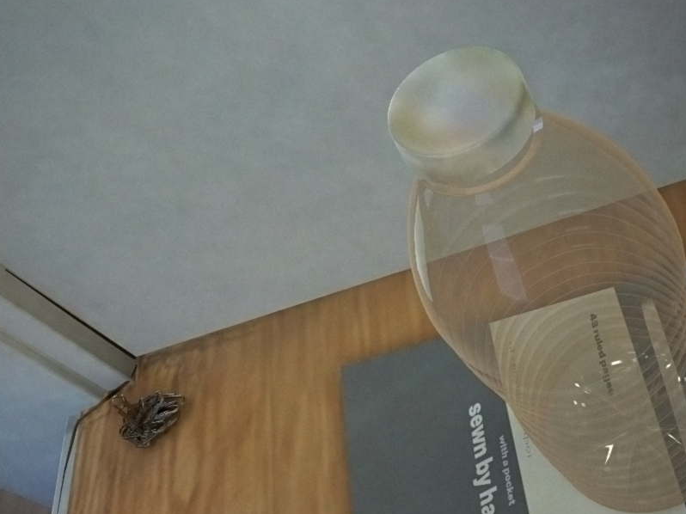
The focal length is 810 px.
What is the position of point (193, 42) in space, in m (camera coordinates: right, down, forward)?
(-0.052, -0.074, 0.279)

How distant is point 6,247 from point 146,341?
0.325 feet

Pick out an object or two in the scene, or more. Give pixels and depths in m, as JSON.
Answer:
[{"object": "clear bottle", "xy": [615, 382], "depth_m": 0.198}]

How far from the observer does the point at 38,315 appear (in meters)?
0.39

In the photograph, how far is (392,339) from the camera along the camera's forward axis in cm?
38.2

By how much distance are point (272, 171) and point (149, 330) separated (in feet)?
0.45

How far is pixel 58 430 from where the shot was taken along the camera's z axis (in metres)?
0.47

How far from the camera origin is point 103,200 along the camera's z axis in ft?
1.12

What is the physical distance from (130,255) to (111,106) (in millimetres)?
93

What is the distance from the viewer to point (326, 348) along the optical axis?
0.40 metres

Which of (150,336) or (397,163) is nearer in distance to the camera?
(397,163)

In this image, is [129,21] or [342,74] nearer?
[129,21]

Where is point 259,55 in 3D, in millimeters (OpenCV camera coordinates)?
(-30, -72, 286)

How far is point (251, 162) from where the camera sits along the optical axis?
0.33m

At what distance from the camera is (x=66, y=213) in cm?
34.6

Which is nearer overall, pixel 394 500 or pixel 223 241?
pixel 394 500

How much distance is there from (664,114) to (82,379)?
314 mm

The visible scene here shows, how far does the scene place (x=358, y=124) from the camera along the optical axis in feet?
1.04
